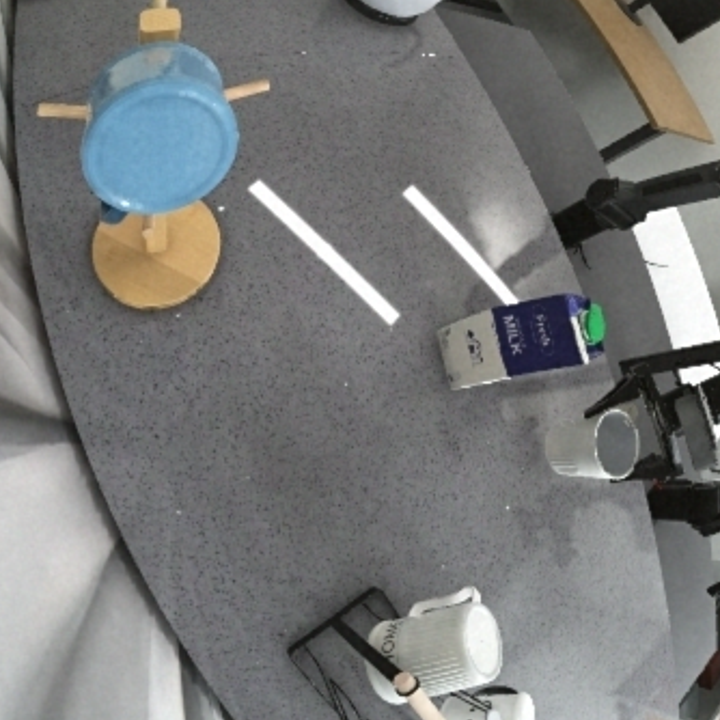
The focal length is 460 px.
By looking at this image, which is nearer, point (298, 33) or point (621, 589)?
point (298, 33)

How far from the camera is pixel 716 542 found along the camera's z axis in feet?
5.45

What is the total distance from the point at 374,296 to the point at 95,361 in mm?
306

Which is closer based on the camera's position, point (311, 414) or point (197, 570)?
point (197, 570)

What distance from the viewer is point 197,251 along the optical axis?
435 mm

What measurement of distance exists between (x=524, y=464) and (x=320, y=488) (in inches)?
11.07

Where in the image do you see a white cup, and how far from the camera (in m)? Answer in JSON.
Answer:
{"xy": [602, 451], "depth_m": 0.522}

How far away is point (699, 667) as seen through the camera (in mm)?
810

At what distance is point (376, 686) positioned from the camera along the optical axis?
1.075ft

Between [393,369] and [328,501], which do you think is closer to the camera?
[328,501]

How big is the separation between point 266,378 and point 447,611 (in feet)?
0.92

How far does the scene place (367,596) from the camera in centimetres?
43.4

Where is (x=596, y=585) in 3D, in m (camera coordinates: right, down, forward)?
(0.367, 0.346, 0.584)

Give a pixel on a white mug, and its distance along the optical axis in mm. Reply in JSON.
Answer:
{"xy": [460, 639], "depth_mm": 307}

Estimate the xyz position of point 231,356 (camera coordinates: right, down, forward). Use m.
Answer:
(-0.127, -0.005, 0.444)

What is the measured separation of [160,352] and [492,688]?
520mm

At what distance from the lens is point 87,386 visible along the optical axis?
38.2cm

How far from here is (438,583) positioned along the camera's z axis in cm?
48.3

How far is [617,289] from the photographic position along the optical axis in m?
0.84
